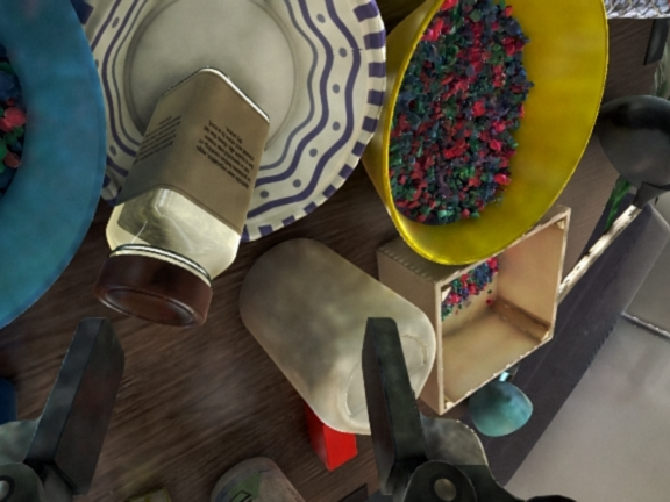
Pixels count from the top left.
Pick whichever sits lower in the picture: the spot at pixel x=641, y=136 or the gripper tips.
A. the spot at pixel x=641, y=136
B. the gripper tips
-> B
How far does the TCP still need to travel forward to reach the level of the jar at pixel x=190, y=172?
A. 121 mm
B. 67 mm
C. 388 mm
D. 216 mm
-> B
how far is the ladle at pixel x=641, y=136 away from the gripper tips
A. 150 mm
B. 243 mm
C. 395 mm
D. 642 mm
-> C
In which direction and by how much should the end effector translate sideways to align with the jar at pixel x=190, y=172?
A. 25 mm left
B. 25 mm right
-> A
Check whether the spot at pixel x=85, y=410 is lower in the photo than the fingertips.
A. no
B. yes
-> B
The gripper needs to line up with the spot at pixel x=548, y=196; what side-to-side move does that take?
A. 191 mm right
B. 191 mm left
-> A
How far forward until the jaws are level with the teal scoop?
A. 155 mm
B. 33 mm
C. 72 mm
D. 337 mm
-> A
